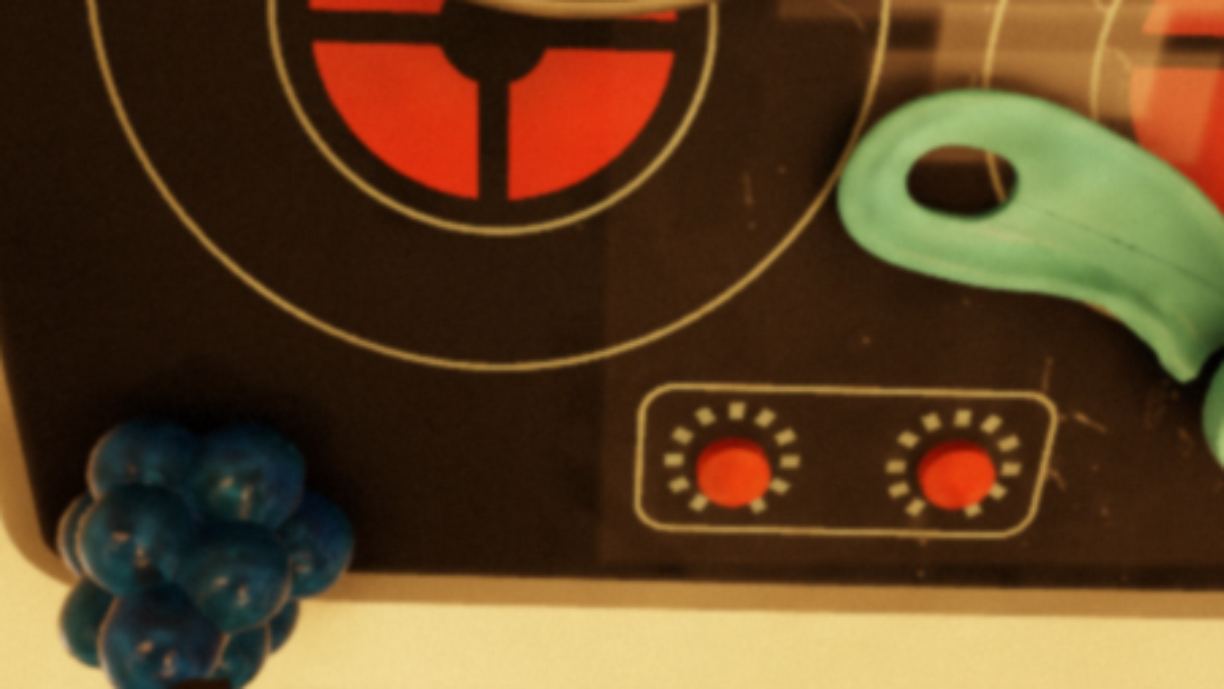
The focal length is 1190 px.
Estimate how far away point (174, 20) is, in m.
0.16
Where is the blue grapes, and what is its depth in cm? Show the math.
Pixel: (171, 587)
Edges: (90, 667), (284, 432)
Span in the image = √((284 - 90)² + (667 - 432)²) = 305 px
Physical span ≈ 4.5 cm
Distance = focal length × physical span / span in the image = 1190 × 4.5 / 305 = 17.6 cm
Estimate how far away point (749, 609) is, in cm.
21.1
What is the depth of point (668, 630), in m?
0.22
